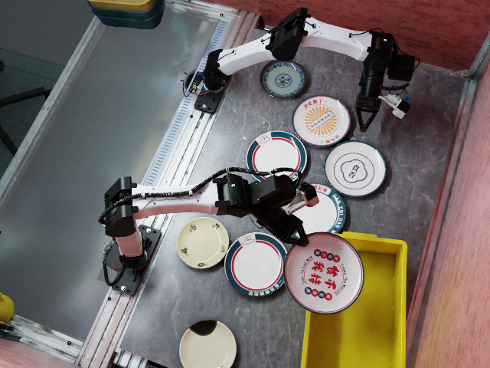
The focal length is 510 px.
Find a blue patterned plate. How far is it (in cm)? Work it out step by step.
Position in the image: (293, 77)
Edge pixels: (259, 79), (307, 79)
Apparent size = 307 − 259 = 48 px
Actual size ≈ 15.1 cm
Depth = focal length × actual size / apparent size = 510 × 15.1 / 48 = 160.4 cm
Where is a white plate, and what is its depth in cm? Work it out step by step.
Position in the image: (331, 284)
Edge pixels: (291, 297), (356, 250)
Apparent size = √((356 − 291)² + (297 − 250)²) = 80 px
Actual size ≈ 19.5 cm
Depth = focal length × actual size / apparent size = 510 × 19.5 / 80 = 124.3 cm
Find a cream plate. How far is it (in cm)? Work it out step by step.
Position in the image: (217, 340)
Edge pixels: (180, 343), (235, 343)
Apparent size = 235 − 180 = 55 px
Actual size ≈ 14.8 cm
Depth = focal length × actual size / apparent size = 510 × 14.8 / 55 = 137.2 cm
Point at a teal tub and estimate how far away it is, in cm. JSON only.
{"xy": [139, 24], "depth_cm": 174.7}
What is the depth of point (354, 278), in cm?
123.7
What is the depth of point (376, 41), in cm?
133.1
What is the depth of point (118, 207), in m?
1.10
